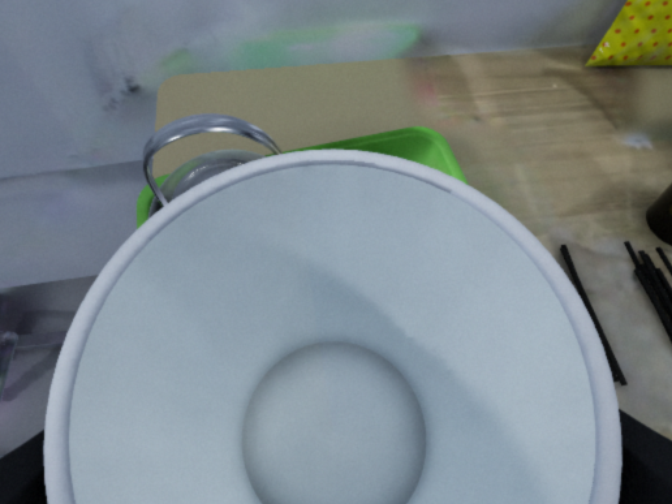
Question: Tell me: the steel kettle seen at (228, 123) or pixel (504, 406), which is nearer the camera?
Answer: pixel (504, 406)

Question: Tell me: pixel (378, 182) or pixel (396, 298), which is nearer the camera?
Answer: pixel (378, 182)

Question: Tell me: pixel (360, 313) or pixel (125, 442), which is nearer the camera?
Answer: pixel (125, 442)

Question: If you stretched a string from pixel (360, 313) straight to the steel kettle seen at (228, 123), how long would it be in cm?
Answer: 17.9 centimetres

Question: Estimate the distance that separates pixel (378, 182) and pixel (125, 442). (in cm)
Answer: 5.8 centimetres

Question: What is the depth value of pixel (310, 417) in cm?
Answer: 13.4 centimetres

Question: Quick one: depth of pixel (232, 464) in cm?
Answer: 11.8 centimetres

Question: How far is pixel (504, 406) away from pixel (232, 464) in cm?
Answer: 7.2 centimetres

